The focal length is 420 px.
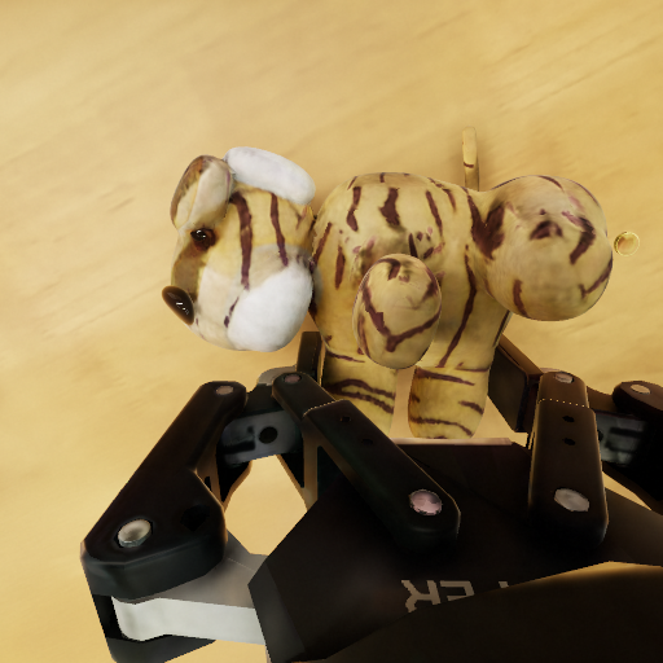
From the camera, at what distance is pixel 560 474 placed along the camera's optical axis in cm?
7.9

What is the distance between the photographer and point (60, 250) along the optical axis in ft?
0.596

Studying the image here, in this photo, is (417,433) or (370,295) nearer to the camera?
(370,295)

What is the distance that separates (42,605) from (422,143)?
295mm

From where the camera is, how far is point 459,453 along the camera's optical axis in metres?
0.095

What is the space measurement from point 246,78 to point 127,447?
0.568 ft

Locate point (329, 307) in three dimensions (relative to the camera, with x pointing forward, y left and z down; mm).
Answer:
(138, 1, -8)

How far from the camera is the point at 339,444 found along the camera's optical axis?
87 millimetres

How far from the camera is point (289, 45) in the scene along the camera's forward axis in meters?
0.166

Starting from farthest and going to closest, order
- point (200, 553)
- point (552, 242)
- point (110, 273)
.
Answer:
point (110, 273) > point (552, 242) > point (200, 553)

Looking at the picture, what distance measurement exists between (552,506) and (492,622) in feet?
0.134

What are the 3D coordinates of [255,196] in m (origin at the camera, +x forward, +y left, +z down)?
(0.124, 0.022, -0.040)

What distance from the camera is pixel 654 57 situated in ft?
0.550

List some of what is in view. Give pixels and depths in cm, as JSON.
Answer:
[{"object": "tiger plushie", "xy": [435, 293], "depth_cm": 9.3}]

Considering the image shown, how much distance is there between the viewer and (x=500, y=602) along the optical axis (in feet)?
0.128

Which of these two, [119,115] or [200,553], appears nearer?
[200,553]

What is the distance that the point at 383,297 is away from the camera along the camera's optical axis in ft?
0.304

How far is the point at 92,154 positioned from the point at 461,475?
0.184 metres
